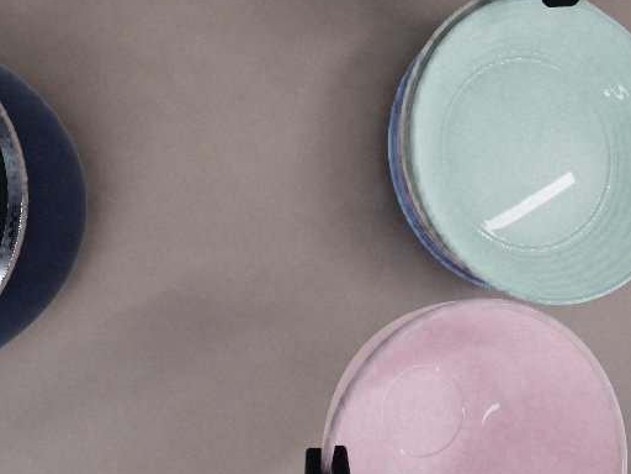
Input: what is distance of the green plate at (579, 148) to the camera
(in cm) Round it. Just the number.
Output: 29
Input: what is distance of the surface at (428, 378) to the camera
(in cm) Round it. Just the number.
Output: 22
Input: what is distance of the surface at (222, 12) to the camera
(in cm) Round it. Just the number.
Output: 26
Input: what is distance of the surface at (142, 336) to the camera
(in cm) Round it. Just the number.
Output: 26
